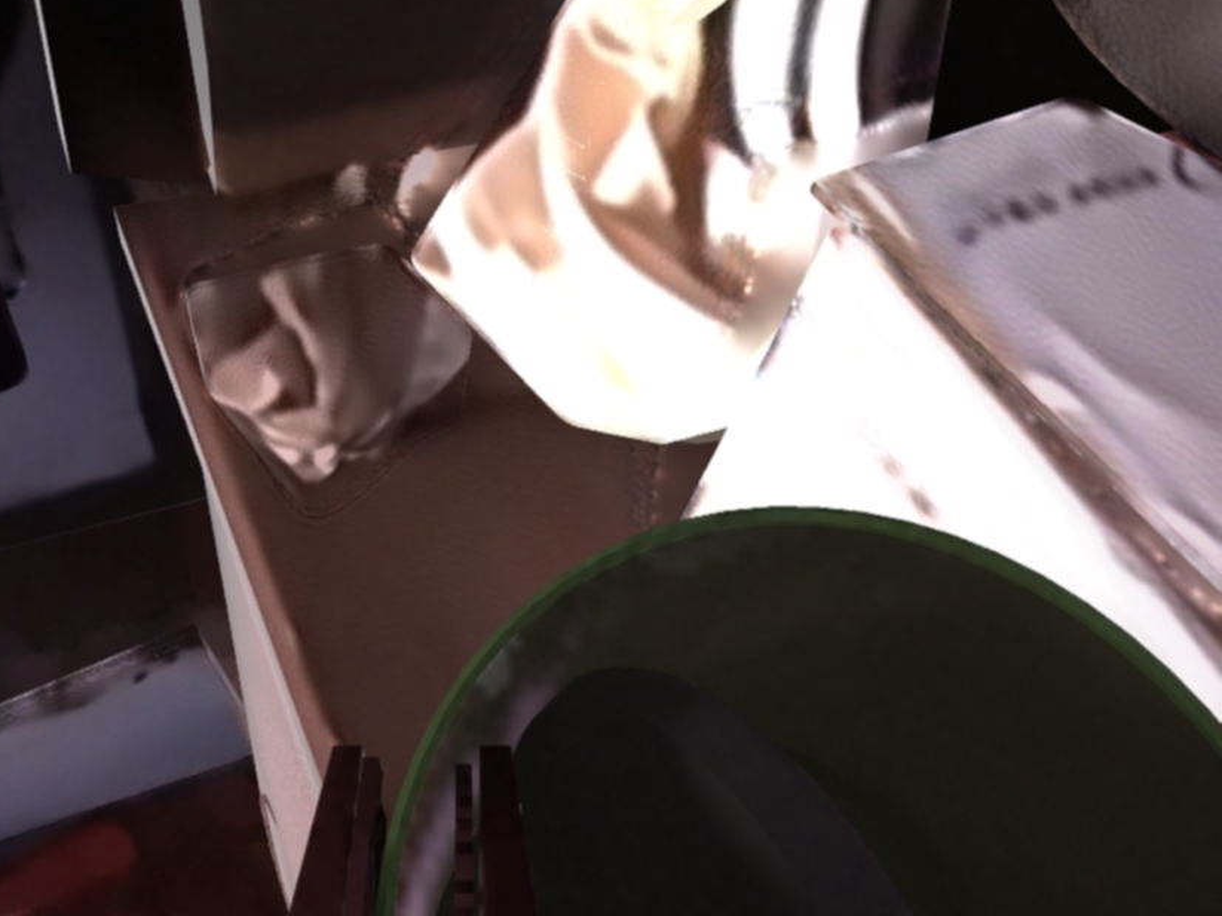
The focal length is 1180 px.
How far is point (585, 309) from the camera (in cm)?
35.1
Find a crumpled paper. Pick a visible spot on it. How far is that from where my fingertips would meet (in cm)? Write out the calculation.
Where the fingertips would meet: pixel (422, 821), depth ≈ 15.1 cm
Crumpled paper: pixel (333, 383), depth ≈ 35.1 cm
Forward = object depth − fingertip depth = 35.1 − 15.1 = 20.0 cm
Right of the fingertips ≈ -3.3 cm
Down from the fingertips ≈ -6.5 cm
Straight-line distance = √(forward² + right² + down²) = √(20.0² + (-3.3)² + (-6.5)²) = 21.3 cm
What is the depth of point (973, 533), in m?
0.223
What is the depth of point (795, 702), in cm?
20.3
